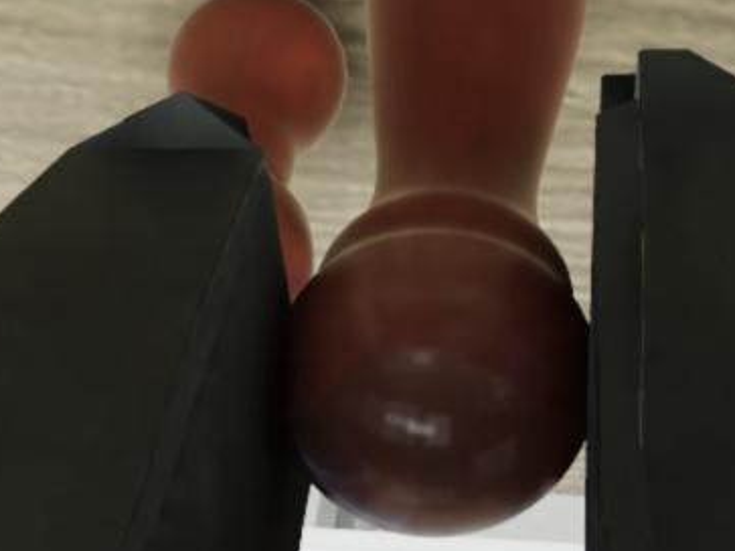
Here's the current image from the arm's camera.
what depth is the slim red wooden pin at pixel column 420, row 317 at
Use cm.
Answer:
About 6.7 centimetres.
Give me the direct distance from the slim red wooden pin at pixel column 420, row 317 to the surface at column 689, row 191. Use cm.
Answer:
About 1.5 centimetres.
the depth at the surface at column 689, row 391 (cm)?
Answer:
About 5.4 centimetres.
